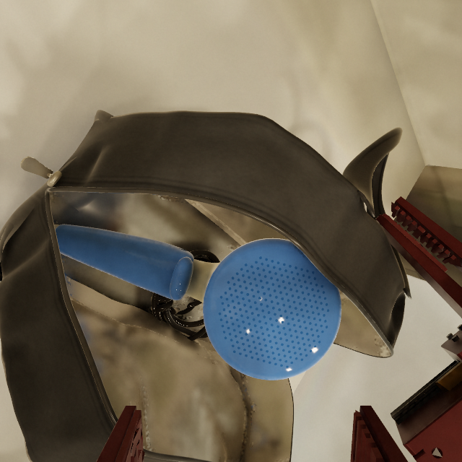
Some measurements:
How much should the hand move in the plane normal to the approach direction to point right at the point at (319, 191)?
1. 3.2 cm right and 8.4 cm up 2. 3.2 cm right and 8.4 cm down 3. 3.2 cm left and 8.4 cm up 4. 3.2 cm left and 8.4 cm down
1
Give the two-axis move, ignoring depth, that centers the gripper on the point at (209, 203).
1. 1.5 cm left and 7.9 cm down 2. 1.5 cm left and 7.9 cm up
2
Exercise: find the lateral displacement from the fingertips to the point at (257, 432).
1.5 cm right
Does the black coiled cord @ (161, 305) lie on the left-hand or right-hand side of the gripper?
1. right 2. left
2
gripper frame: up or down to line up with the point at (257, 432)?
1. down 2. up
1
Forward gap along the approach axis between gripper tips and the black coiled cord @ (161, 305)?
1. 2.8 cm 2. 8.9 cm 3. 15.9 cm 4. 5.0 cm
3
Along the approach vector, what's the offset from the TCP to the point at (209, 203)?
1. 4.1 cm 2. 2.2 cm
1
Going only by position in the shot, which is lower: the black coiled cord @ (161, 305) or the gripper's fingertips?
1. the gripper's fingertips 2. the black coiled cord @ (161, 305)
1
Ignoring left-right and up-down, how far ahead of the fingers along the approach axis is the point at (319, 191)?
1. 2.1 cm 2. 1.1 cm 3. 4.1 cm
3
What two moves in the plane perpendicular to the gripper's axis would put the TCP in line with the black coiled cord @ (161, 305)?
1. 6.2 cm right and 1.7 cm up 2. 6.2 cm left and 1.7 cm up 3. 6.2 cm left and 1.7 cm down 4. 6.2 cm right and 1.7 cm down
3
